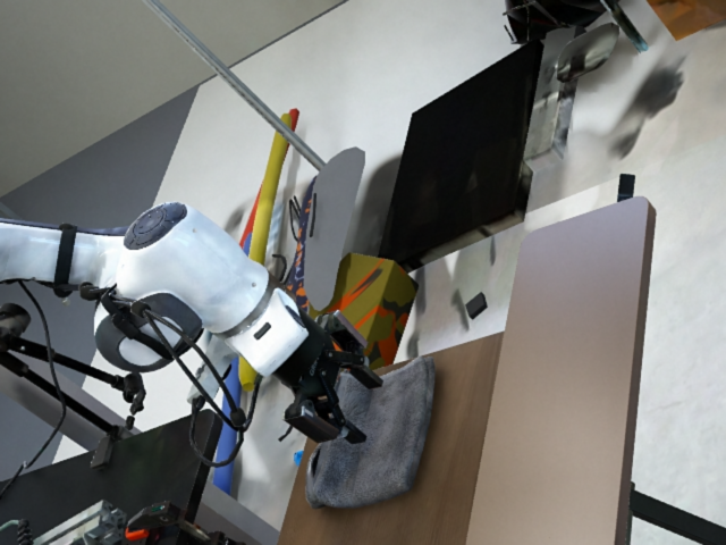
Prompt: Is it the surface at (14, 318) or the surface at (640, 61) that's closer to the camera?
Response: The surface at (14, 318).

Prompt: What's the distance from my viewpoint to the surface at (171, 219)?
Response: 1.21 m.

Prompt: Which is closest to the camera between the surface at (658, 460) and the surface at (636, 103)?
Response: The surface at (658, 460).

